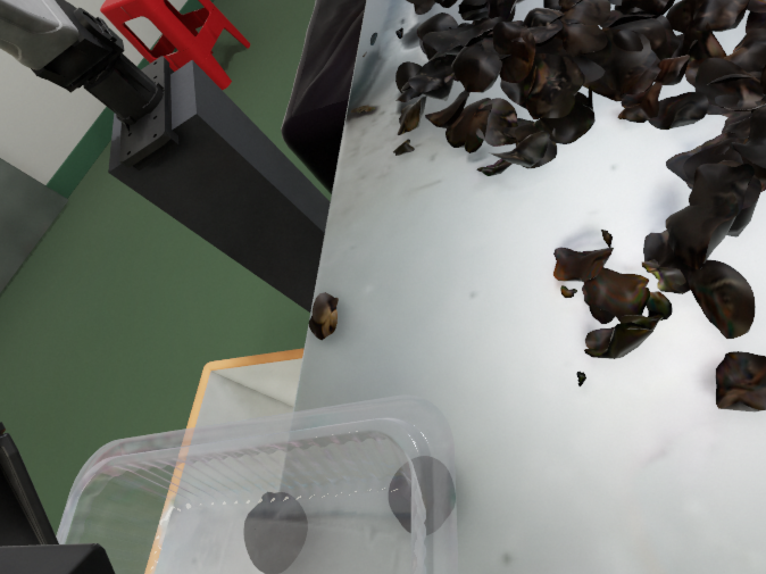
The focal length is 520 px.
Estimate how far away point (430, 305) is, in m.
0.358
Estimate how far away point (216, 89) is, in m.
0.745
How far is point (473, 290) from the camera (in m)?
0.350
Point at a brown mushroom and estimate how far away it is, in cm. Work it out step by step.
Position in the image: (324, 321)
Edge pixels: (319, 339), (329, 294)
Size in pixels = √((329 − 319)² + (339 − 294)²) = 46 px
Actual size ≈ 3.6 cm
Depth = focal length × actual size ÷ size in pixels = 520 × 3.6 ÷ 46 = 40.7 cm
